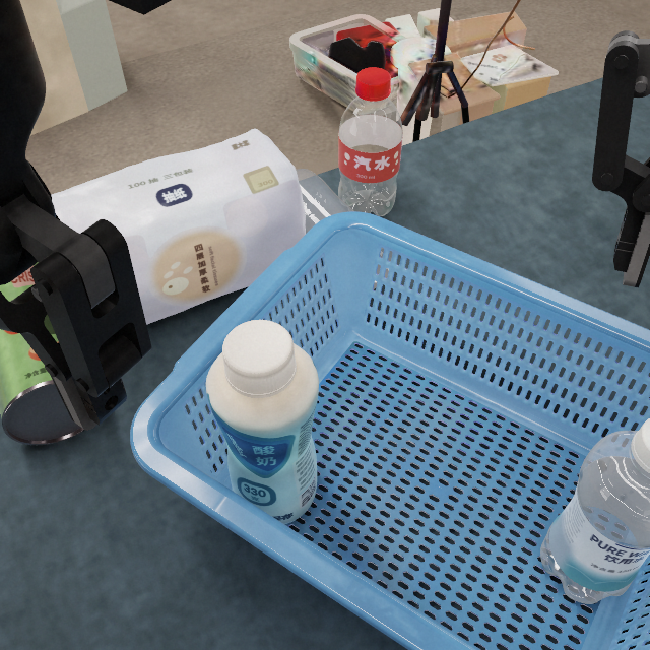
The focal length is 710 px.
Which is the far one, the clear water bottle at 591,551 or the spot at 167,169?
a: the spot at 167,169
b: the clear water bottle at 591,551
a: the spot at 167,169
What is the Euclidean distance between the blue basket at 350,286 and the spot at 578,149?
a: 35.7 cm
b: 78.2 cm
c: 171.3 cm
a: 35.7 cm
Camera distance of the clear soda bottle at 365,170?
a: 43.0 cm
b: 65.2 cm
b: 65.2 cm
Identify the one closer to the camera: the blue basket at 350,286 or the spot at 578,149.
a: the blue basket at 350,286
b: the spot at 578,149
a: the blue basket at 350,286
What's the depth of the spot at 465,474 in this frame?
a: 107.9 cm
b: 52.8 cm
b: 52.8 cm
